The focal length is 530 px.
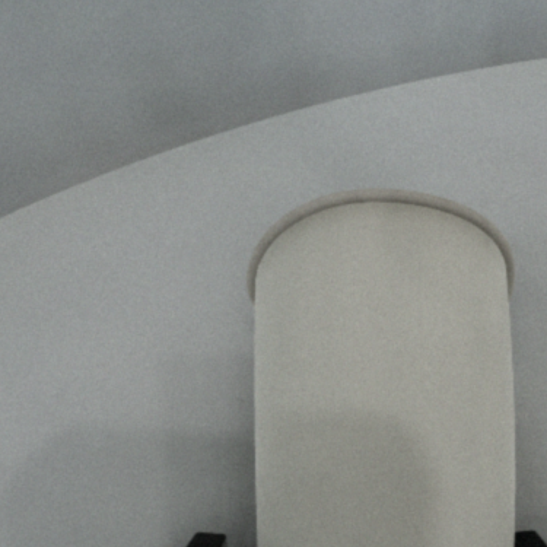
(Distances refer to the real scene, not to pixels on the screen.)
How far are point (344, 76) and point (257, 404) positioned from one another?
226 millimetres

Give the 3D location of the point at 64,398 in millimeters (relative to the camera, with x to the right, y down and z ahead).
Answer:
(-68, 39, 159)

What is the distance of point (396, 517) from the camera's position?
0.077 m

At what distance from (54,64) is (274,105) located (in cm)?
11.8

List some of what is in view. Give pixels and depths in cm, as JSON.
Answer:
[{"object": "paper cup", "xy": [394, 398], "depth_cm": 8.6}]

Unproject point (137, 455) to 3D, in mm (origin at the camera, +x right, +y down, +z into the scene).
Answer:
(-40, 52, 145)

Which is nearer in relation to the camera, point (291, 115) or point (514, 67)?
point (291, 115)

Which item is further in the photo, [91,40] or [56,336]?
[91,40]

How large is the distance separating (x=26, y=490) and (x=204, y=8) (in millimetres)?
206

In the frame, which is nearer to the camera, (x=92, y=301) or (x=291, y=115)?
(x=92, y=301)

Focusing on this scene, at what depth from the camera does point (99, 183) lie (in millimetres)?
233

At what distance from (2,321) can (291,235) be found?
0.129 metres

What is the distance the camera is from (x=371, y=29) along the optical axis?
268 mm

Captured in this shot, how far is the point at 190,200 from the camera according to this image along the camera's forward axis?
219mm

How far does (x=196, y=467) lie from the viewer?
0.141m

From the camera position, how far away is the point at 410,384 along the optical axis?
0.286ft

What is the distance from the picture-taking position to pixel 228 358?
16.6cm

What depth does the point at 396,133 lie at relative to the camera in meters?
0.246
